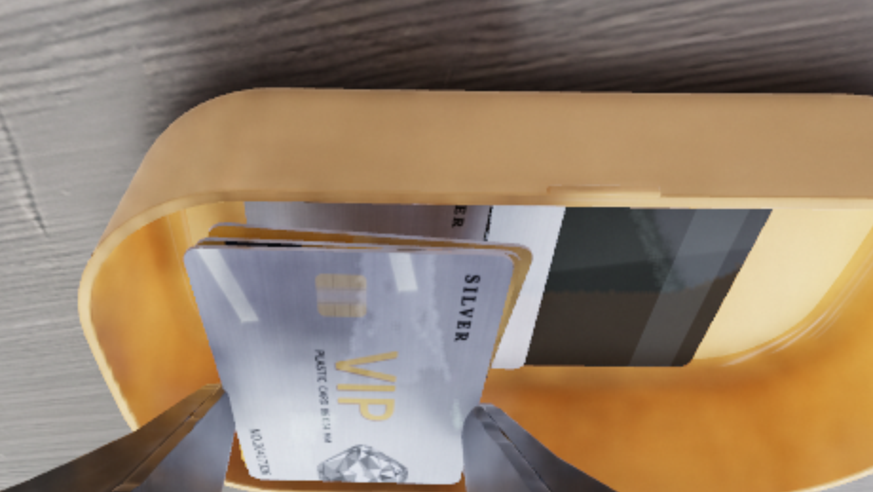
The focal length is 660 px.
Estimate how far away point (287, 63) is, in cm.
13.7
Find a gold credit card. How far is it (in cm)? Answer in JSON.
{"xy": [247, 230], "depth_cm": 10.7}
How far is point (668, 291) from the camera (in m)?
0.175
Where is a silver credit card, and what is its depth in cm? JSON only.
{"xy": [338, 342], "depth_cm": 12.5}
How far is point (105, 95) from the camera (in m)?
0.143
